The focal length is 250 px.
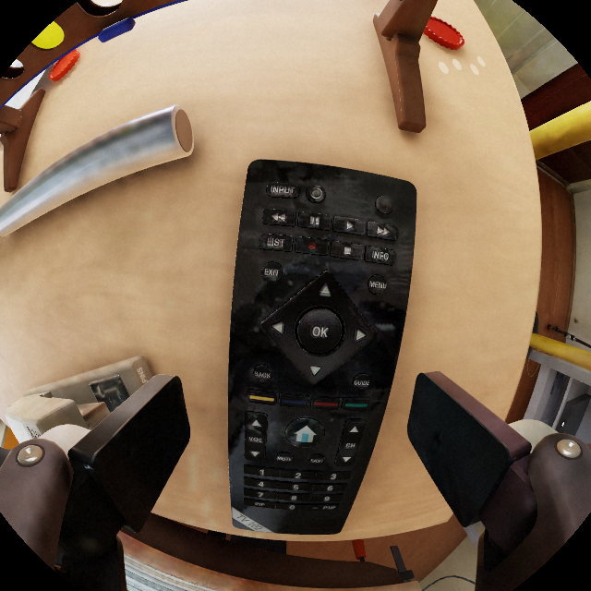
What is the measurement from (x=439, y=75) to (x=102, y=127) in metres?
0.19

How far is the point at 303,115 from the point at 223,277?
0.260ft

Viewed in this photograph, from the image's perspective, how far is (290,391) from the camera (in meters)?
0.08

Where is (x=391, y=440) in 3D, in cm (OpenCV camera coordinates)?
(4.9, 7.4, 10.8)

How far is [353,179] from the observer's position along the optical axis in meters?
0.07

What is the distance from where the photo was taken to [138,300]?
0.10 m

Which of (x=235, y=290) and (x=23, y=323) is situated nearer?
(x=235, y=290)

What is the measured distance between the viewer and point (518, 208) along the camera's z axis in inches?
3.78

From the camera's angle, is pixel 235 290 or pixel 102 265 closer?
pixel 235 290

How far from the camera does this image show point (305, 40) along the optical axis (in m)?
0.09

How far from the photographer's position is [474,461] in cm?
3.1

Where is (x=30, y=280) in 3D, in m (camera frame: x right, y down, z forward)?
(-0.170, -0.010, 0.097)

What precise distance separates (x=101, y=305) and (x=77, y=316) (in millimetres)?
22

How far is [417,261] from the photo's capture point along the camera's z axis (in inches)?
3.89

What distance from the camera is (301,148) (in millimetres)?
93

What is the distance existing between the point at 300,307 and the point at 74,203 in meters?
0.14

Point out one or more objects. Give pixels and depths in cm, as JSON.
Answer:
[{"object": "black remote", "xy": [334, 378], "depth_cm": 7.6}]
